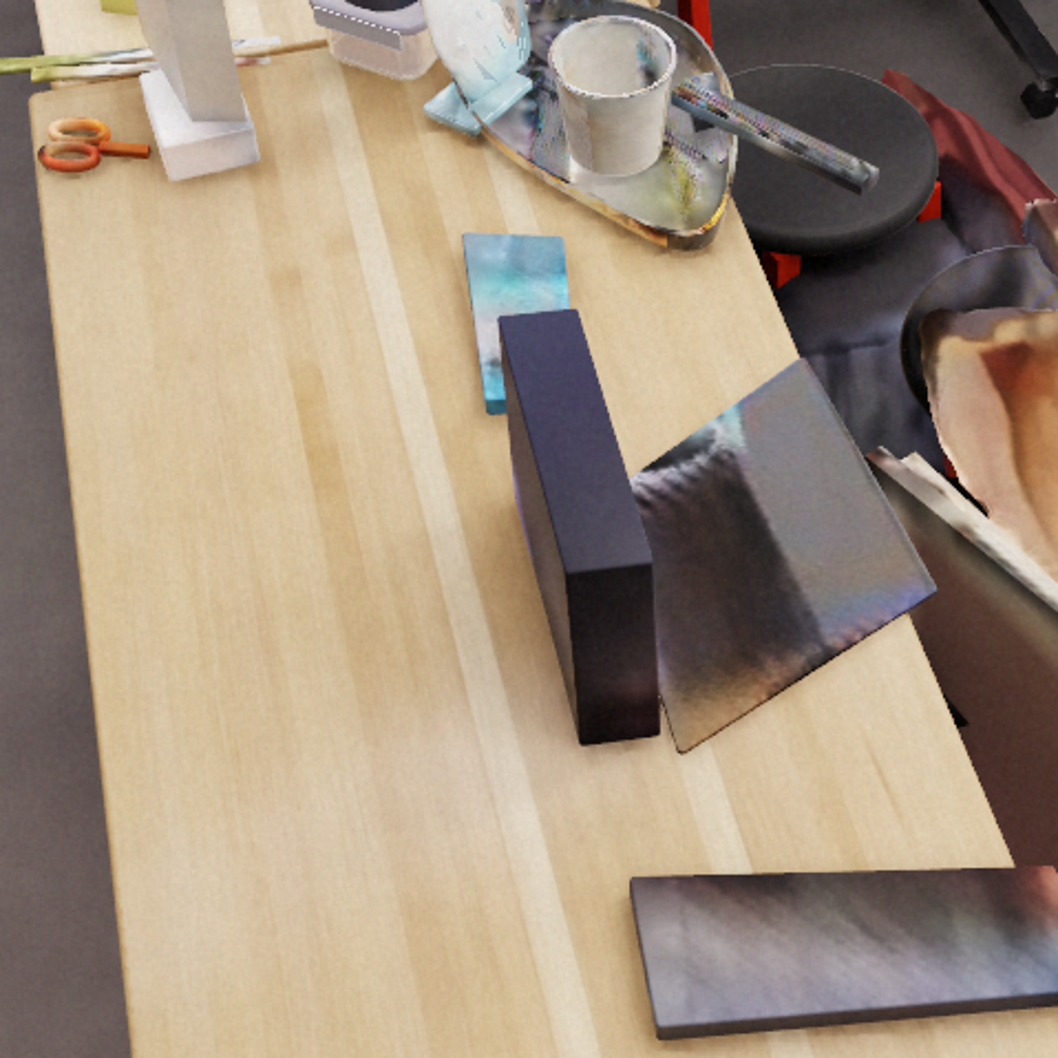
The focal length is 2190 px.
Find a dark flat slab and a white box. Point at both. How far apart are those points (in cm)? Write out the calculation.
Dark flat slab: pixel (743, 964), depth ≈ 142.8 cm
White box: pixel (177, 9), depth ≈ 185.3 cm
Offset in the image plane ≈ 83.8 cm
Depth offset = 185.3 − 142.8 = 42.5 cm
Total distance = √(offset in the image plane² + depth offset²) = √(83.8² + 42.5²) = 94.0 cm
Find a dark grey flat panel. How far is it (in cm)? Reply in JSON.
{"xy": [785, 579], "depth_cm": 166.7}
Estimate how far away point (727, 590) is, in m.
1.658
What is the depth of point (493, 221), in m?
1.936
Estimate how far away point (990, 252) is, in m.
2.186
